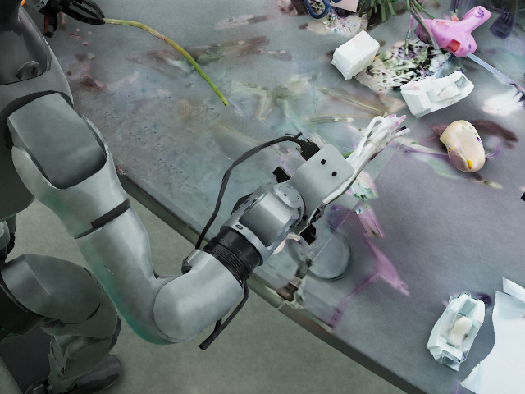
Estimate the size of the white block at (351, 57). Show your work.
Physical size ≈ 7.2 cm
Edges: (338, 69), (374, 39)
Apparent size = √((374 − 338)² + (69 − 39)²) = 47 px
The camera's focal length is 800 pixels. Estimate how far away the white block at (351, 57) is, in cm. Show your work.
Depth = focal length × physical size ÷ apparent size = 800 × 7.2 ÷ 47 = 122.6 cm
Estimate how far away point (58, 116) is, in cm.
75.5
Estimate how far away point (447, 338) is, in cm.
107.1
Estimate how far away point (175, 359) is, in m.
1.773
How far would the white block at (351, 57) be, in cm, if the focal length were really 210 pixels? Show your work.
Depth = focal length × physical size ÷ apparent size = 210 × 7.2 ÷ 47 = 32.2 cm
